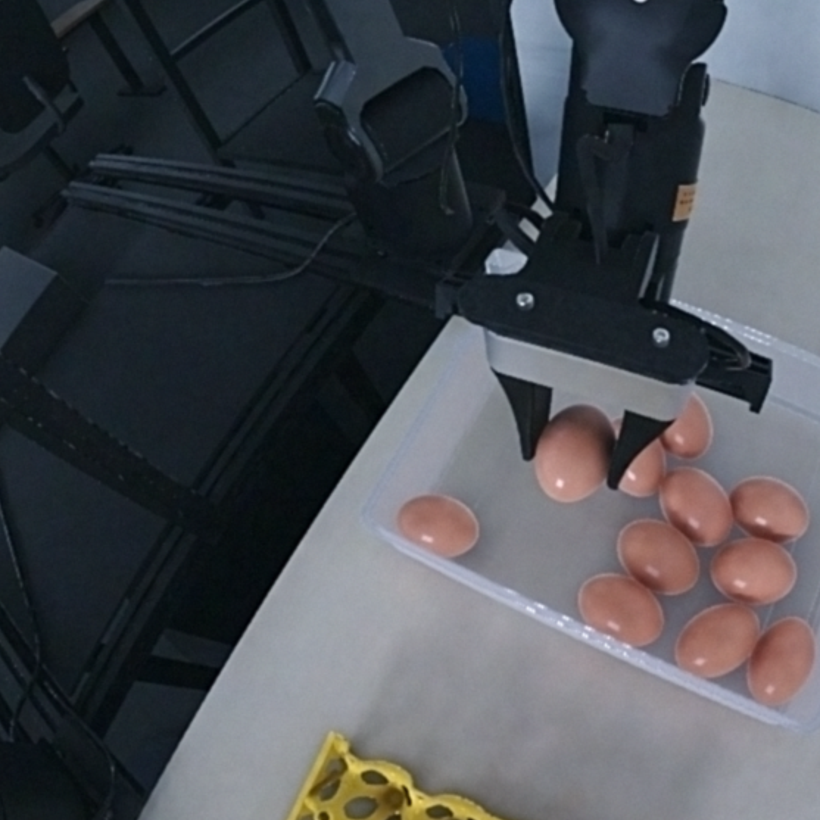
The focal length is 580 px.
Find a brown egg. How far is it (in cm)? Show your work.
Pixel: (579, 449)
Edges: (561, 501), (587, 403)
Size in the image = sqrt((587 - 561)^2 + (501 - 403)^2) = 101 px
True size ≈ 5.5 cm
Depth = focal length * true size / size in the image = 580 * 5.5 / 101 = 31.6 cm
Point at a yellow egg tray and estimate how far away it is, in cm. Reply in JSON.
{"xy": [383, 794], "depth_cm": 34.9}
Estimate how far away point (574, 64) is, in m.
0.17
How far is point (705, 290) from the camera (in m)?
0.46
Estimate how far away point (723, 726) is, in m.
0.33
